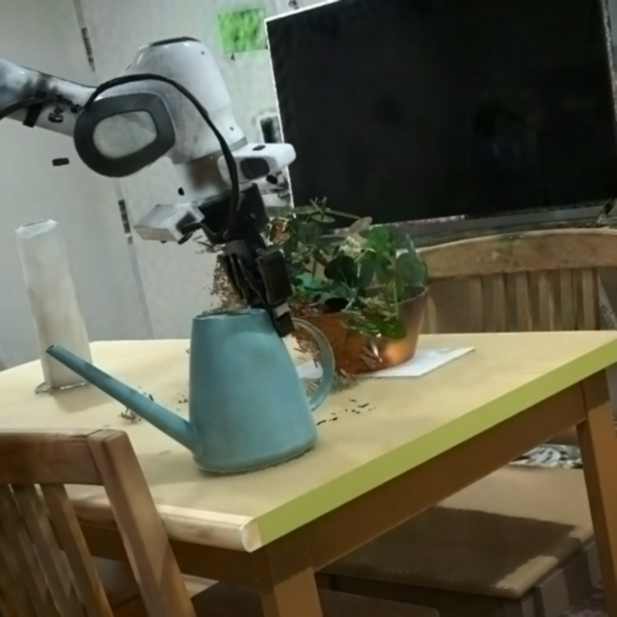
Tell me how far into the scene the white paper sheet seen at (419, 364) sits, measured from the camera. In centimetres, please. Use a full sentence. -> The white paper sheet seen at (419, 364) has a depth from the camera of 176 cm.
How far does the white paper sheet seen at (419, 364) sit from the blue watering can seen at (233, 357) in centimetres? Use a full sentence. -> Between the blue watering can seen at (233, 357) and the white paper sheet seen at (419, 364), the distance is 44 cm.
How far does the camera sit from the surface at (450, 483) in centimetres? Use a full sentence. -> The surface at (450, 483) appears at a camera distance of 149 cm.
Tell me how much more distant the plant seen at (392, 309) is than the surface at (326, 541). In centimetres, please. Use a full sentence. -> The plant seen at (392, 309) sits deeper in the scene than the surface at (326, 541), by 39 cm.
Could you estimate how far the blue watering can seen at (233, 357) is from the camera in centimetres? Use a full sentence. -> The distance from the camera to the blue watering can seen at (233, 357) comes out to 138 cm.
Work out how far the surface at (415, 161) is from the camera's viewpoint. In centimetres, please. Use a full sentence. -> The surface at (415, 161) sits 327 cm from the camera.
